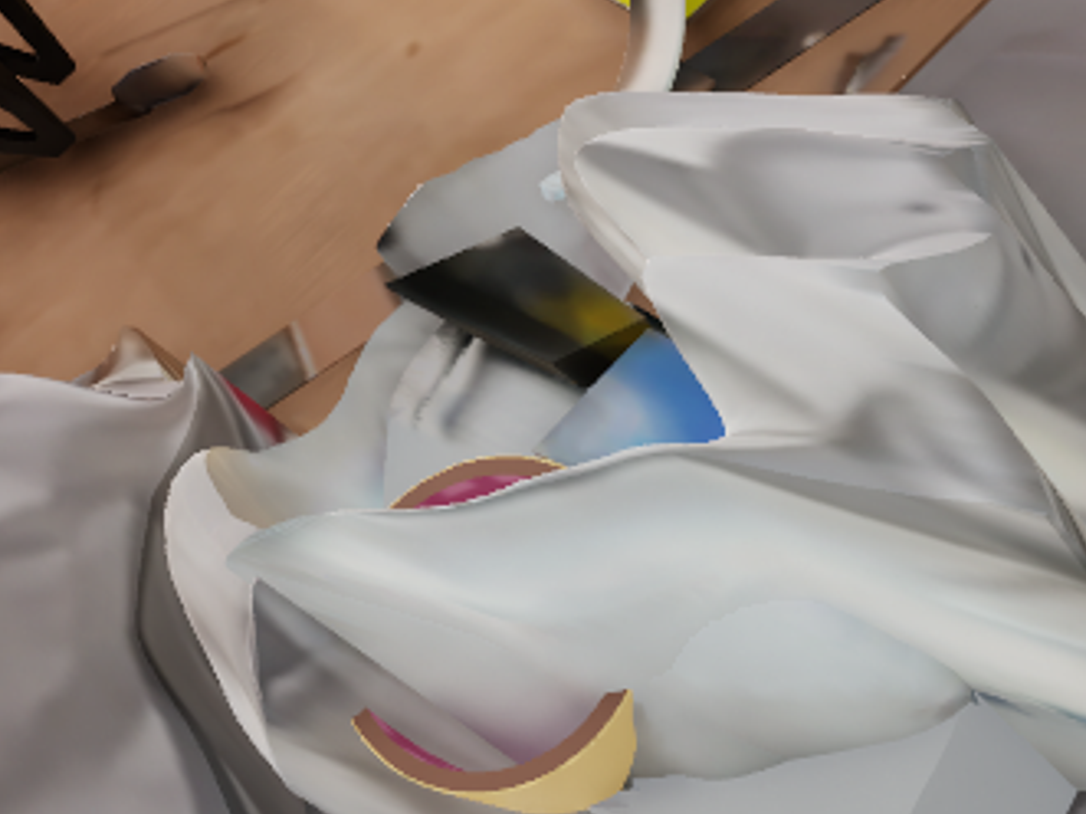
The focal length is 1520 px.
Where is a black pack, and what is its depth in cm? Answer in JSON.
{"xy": [546, 316], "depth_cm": 44.7}
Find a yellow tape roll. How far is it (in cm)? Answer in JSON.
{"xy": [595, 776], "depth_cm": 37.8}
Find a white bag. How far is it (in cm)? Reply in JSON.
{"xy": [880, 405], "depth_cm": 32.6}
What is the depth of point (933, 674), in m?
0.367
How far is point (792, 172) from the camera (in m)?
0.401
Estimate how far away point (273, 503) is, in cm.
44.3
